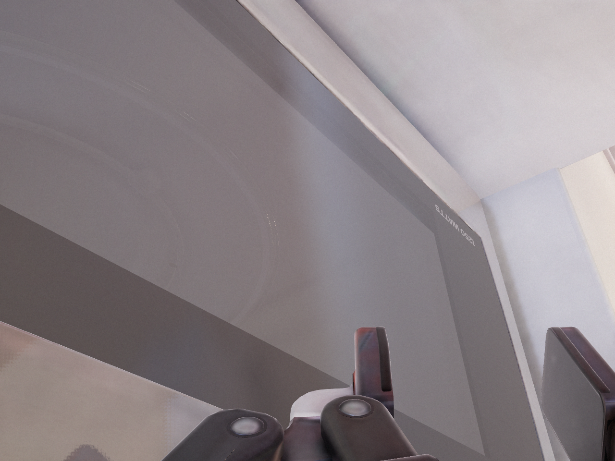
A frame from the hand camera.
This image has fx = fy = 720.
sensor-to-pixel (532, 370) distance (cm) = 47.6
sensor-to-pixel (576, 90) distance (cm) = 47.2
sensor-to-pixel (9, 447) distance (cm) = 13.5
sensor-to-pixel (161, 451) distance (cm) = 16.6
